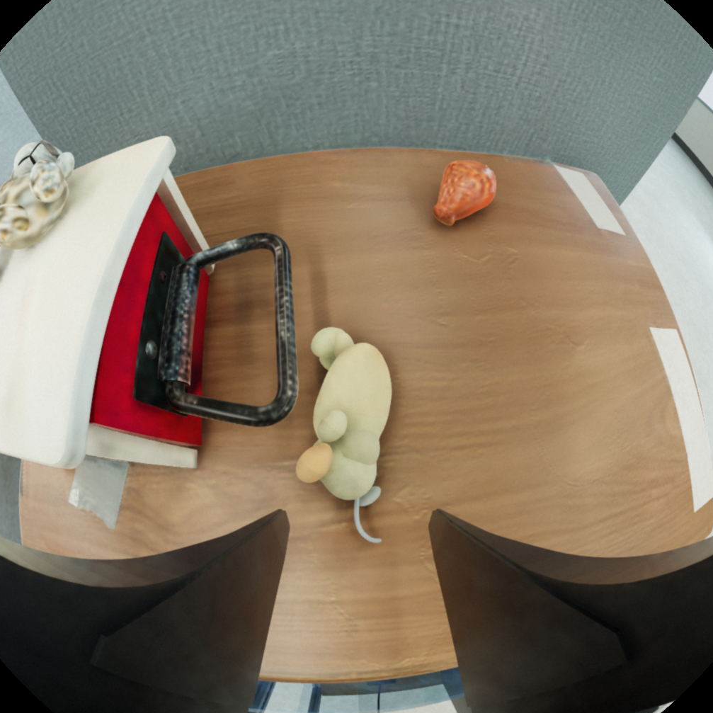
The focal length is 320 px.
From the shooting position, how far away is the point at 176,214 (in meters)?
0.142

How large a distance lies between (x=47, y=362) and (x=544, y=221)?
321 millimetres

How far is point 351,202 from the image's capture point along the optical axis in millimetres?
223

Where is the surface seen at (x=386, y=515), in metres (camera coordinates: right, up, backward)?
(0.015, -0.081, -0.150)

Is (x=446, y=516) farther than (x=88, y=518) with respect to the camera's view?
No

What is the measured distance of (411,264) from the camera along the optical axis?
0.203 m

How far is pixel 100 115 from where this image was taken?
16.3cm

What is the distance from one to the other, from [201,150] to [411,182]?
197 mm

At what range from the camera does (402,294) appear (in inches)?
7.66

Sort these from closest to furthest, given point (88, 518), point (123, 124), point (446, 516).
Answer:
point (446, 516) < point (88, 518) < point (123, 124)

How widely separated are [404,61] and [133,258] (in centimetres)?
24.2

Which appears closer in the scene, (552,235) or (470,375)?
(470,375)

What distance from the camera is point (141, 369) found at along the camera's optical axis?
110 millimetres

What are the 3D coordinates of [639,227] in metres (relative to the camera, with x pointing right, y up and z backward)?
(1.513, 0.687, -1.158)

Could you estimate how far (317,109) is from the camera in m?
0.218

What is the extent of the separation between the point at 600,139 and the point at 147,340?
43.7 centimetres

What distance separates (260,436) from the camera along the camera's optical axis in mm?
164
